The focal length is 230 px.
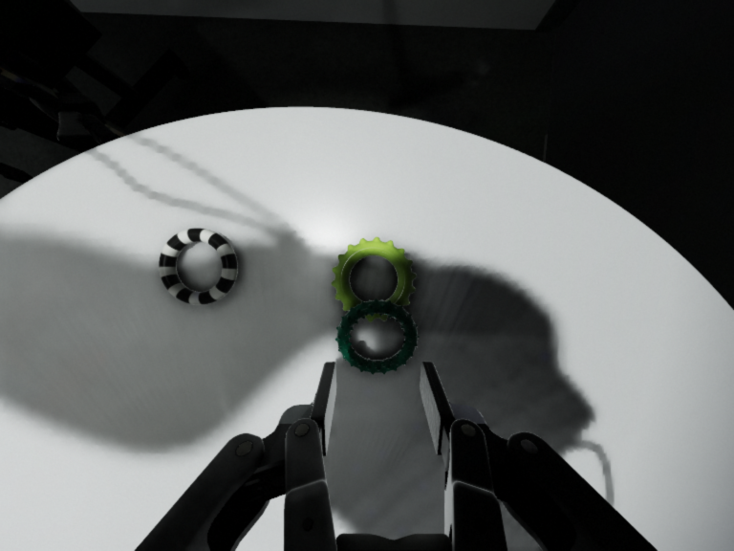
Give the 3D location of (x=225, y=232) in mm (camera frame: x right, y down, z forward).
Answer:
(-115, -34, 187)

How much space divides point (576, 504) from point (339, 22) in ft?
5.96

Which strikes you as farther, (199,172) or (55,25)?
(55,25)

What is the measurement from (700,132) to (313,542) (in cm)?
117.1

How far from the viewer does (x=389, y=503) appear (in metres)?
0.19

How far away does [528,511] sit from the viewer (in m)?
0.08

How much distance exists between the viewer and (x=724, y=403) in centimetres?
18.3

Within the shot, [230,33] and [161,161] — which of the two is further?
[230,33]

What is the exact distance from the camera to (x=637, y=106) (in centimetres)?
78.3

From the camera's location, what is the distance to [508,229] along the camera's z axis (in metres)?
0.18

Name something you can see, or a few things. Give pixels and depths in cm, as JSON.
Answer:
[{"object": "yellow green ring", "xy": [350, 298], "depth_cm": 17.5}]

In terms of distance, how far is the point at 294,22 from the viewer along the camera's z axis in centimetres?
122.0

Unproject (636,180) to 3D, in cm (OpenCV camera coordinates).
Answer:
(90.2, -31.8, 77.2)

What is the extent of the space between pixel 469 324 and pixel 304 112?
0.21 metres

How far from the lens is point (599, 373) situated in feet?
0.60

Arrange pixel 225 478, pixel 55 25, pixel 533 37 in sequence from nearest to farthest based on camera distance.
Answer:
pixel 225 478 → pixel 55 25 → pixel 533 37

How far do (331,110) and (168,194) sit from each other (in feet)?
0.48

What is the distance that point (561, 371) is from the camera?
0.607 feet
